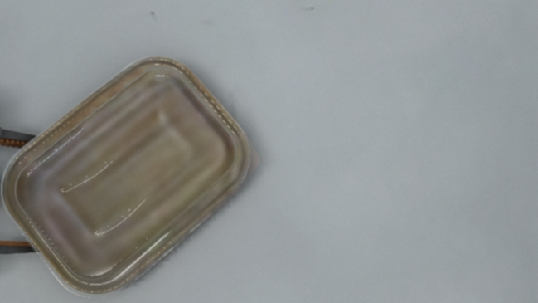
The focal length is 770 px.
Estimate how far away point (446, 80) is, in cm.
63.5
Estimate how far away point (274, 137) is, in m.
0.608
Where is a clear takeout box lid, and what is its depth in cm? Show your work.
Position in the image: (64, 198)
Opposite edges: (34, 251), (216, 98)
Size in pixels = sqrt((216 - 34)**2 + (251 - 98)**2) = 238 px
True size ~ 16.8 cm
Distance from the camera = focal length * true size / size in pixels = 770 * 16.8 / 238 = 54.4 cm
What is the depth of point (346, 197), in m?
0.600
